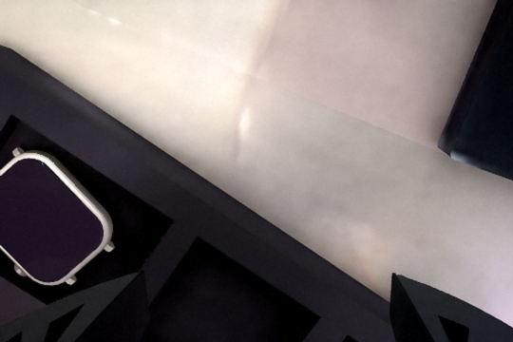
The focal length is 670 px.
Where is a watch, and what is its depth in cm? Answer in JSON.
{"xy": [65, 233], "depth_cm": 23.9}
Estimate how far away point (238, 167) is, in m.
0.263
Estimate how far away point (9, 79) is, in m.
0.226
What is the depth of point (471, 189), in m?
0.266
